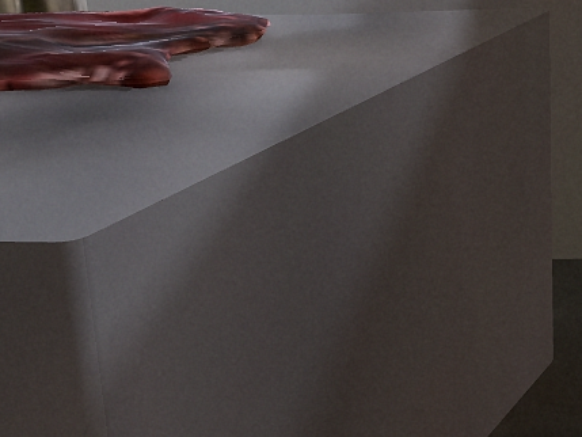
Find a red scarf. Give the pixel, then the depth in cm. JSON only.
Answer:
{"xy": [6, 54], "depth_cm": 66.4}

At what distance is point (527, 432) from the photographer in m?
0.746

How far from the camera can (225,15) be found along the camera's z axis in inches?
29.57

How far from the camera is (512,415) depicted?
0.767 metres

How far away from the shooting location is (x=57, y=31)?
70.9 cm

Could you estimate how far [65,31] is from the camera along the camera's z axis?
27.94 inches

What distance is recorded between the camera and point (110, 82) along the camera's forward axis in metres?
0.627
